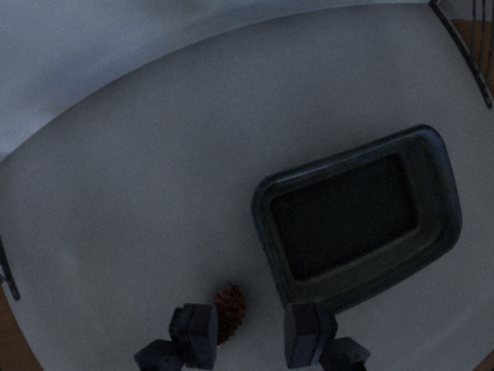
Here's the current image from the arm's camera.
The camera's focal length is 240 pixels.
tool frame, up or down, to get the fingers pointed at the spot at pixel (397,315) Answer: Down
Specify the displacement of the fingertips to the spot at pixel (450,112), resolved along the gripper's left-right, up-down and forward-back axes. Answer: Right: 0.251 m / up: 0.132 m / forward: 0.135 m
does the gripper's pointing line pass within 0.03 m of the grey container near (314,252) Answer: No
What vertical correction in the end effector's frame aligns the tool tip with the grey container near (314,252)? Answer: Down: 0.011 m
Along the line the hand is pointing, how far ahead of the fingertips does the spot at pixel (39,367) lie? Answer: 0.025 m
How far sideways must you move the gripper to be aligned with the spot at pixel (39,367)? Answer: Left: 0.350 m
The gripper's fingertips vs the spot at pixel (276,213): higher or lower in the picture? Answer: Lower
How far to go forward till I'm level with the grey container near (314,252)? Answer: 0.084 m
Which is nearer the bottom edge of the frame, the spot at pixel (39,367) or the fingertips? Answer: The spot at pixel (39,367)
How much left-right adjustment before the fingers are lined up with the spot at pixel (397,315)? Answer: Right: 0.164 m
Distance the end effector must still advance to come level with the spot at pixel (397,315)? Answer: 0.060 m
